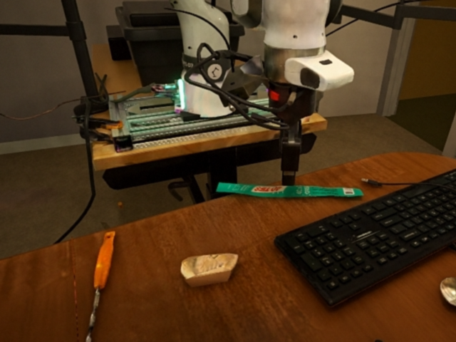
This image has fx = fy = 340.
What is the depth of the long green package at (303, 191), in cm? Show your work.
Real size ≈ 26.1 cm
Edges: (217, 188), (363, 194)
Apparent size = √((363 − 217)² + (194 − 188)²) = 146 px
Depth = focal length × real size / apparent size = 340 × 26.1 / 146 = 60.8 cm
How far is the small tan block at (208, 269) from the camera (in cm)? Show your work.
Real size ≈ 6.7 cm
Edges: (181, 272), (234, 267)
Apparent size = √((234 − 181)² + (272 − 267)²) = 53 px
Depth = focal length × real size / apparent size = 340 × 6.7 / 53 = 43.0 cm
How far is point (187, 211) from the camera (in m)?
0.565
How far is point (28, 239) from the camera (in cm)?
157.8
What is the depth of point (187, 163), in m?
0.871
